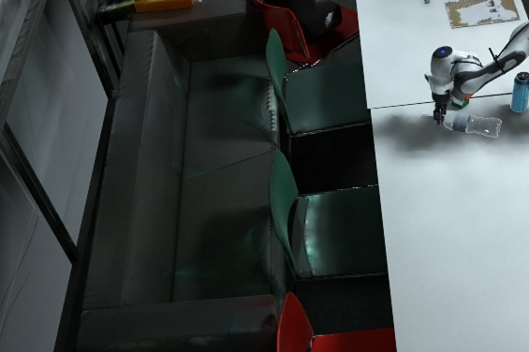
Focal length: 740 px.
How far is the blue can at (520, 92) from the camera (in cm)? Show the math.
Actual span ≈ 16.5 cm
Edge pixels: (518, 112), (524, 72)
Apparent span = √((524 − 518)² + (112 − 72)²) = 40 px
Depth = focal length × actual span / apparent span = 740 × 16.5 / 40 = 305.2 cm
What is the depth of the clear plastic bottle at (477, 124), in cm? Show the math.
Actual span ≈ 22.0 cm
Edge pixels: (443, 118), (499, 128)
Apparent span = √((499 − 443)² + (128 − 118)²) = 57 px
Depth = focal length × actual span / apparent span = 740 × 22.0 / 57 = 285.6 cm
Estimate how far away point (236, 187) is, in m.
3.52
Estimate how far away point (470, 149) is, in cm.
291.5
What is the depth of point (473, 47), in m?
3.29
